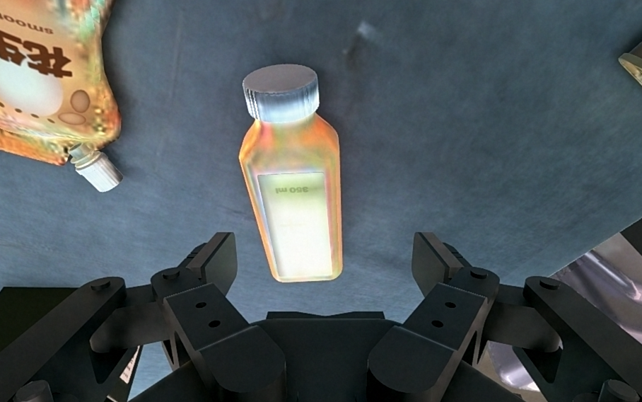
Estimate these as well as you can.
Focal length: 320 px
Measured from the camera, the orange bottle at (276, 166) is 19 centimetres away.
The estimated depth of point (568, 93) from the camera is 21 centimetres.
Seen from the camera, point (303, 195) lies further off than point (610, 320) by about 13 centimetres.
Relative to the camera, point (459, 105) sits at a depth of 21 centimetres.
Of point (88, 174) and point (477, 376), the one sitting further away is point (88, 174).
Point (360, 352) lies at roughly 7 centimetres from the camera.
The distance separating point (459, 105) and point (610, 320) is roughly 16 centimetres.
